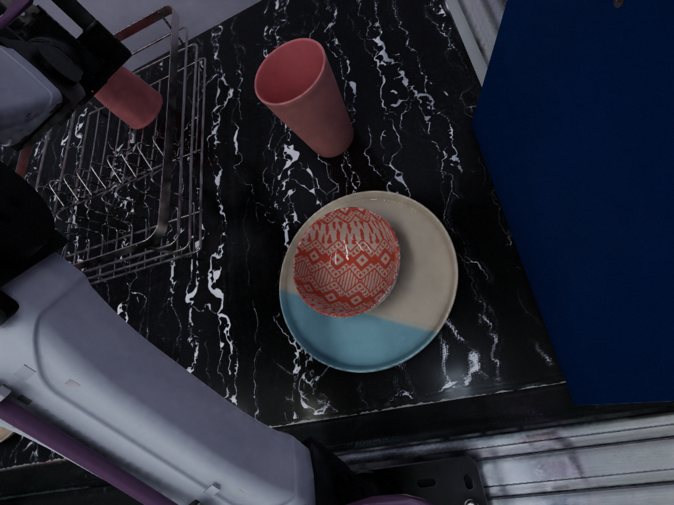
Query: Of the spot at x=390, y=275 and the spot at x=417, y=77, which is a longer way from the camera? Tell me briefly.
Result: Probably the spot at x=417, y=77.
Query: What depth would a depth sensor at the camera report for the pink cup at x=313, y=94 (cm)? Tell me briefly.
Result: The camera is 39.9 cm from the pink cup at x=313, y=94.
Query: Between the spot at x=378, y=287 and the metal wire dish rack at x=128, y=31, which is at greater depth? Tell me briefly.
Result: The metal wire dish rack at x=128, y=31 is further away.
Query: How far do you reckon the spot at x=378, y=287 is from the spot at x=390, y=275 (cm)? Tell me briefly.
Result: Close to 1.9 cm.
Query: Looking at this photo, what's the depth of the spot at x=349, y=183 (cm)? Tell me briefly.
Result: Somewhere near 49.1 cm.
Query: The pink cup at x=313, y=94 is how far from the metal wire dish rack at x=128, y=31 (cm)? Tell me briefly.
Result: I get 42.3 cm.
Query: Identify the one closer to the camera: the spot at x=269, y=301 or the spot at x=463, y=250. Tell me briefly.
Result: The spot at x=463, y=250.
